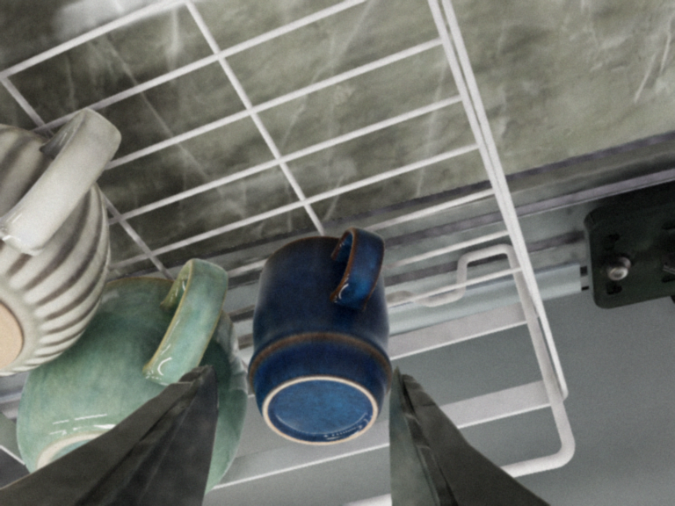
Q1. Say which is nearer to the lens: the point at 172,407 or the white wire dish rack seen at 527,398. Reply in plain English.
A1. The point at 172,407, it seems.

Q2. depth check: the point at 272,11 beyond the point at 577,470?
A2. No.

Q3. Range to the small dark blue cup seen at 325,313? Reply in plain English.
A3. Looks like 28.1 centimetres.

Q4. Tell me the distance from the viewpoint to the point at 196,299. Reply in plain English.
A4. Approximately 27.7 centimetres.

Q5. Check if the point at 369,372 is closer to camera than the point at 343,102.
A5. Yes.

Q6. How far are the white wire dish rack seen at 527,398 and the small dark blue cup seen at 325,313 from each other? Reply in plain English.
A6. My estimate is 10.8 centimetres.

Q7. How far does the point at 577,470 sit from the point at 172,407? Reply in plain English.
A7. Somewhere around 52.8 centimetres.

Q8. How far is the point at 393,148 from me, looking through this camera? Reply in plain English.
A8. About 34.3 centimetres.

